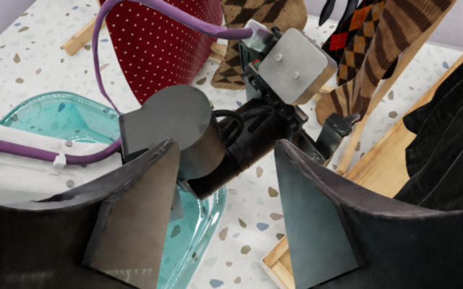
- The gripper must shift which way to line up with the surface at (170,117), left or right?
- Left
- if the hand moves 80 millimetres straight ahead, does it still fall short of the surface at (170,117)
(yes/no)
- No
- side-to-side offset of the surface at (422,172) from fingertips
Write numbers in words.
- One hundred thirty-two millimetres to the right
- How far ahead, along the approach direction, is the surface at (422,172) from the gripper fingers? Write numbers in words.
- Six millimetres
